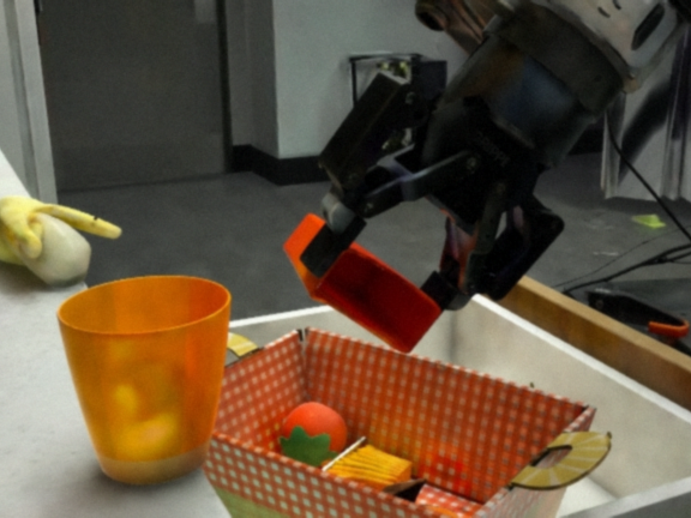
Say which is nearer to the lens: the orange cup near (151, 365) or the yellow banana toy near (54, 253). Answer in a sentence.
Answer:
Of the orange cup near (151, 365) and the yellow banana toy near (54, 253), nearest the camera position is the orange cup.
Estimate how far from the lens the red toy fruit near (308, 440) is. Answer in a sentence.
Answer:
The range from the camera to the red toy fruit near (308, 440) is 740 mm.
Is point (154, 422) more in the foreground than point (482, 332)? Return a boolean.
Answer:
True
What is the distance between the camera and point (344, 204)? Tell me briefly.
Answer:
The camera depth at point (344, 204) is 474 mm.
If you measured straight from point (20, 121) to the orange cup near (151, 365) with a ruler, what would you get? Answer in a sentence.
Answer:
The 3D distance between point (20, 121) and the orange cup near (151, 365) comes to 1707 mm.
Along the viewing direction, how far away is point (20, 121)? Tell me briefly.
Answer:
The depth of point (20, 121) is 1995 mm.
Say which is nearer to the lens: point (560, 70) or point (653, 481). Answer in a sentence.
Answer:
In the depth comparison of point (560, 70) and point (653, 481), the closer one is point (560, 70).
